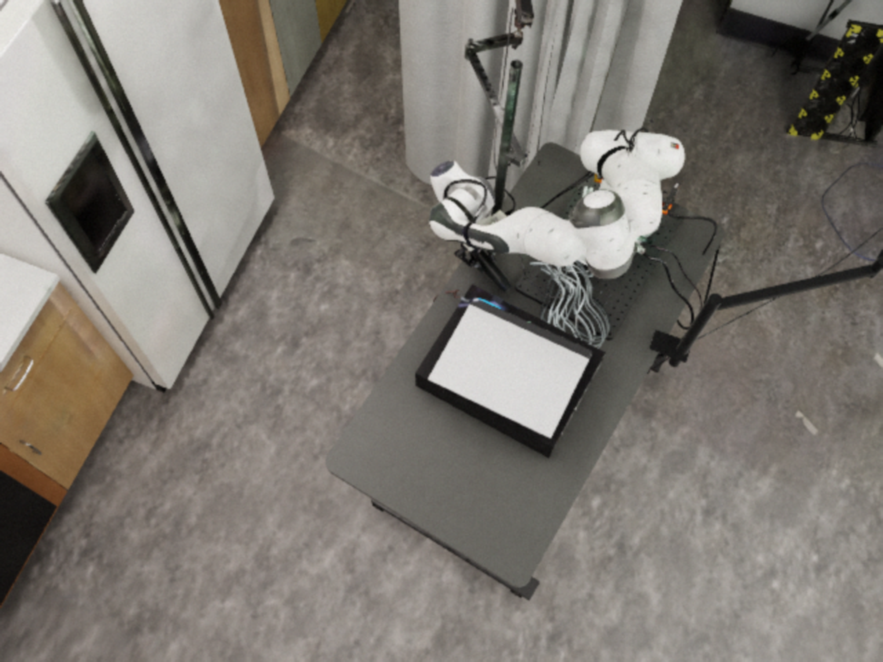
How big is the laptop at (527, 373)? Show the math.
True size ≈ 34.0 cm
Edge pixels: (451, 337), (572, 395)
Size in pixels = √((572 - 451)² + (395 - 337)²) = 134 px
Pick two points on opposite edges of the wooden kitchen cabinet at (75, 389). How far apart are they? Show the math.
True size ≈ 45.3 cm
Edge pixels: (29, 464), (106, 339)
Size in pixels = √((106 - 29)² + (464 - 339)²) = 147 px
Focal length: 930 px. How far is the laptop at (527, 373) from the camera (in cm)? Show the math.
Distance = focal length · true size / size in pixels = 930 · 34.0 / 134 = 236.0 cm
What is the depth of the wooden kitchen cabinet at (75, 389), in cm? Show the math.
Distance = focal length · true size / size in pixels = 930 · 45.3 / 147 = 286.6 cm
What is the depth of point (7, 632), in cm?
304.1
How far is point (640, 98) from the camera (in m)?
2.881
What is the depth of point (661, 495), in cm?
323.9
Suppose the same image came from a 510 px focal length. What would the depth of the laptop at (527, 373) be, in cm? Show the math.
Distance = focal length · true size / size in pixels = 510 · 34.0 / 134 = 129.4 cm
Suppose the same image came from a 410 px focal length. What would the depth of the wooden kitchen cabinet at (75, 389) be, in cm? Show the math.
Distance = focal length · true size / size in pixels = 410 · 45.3 / 147 = 126.3 cm
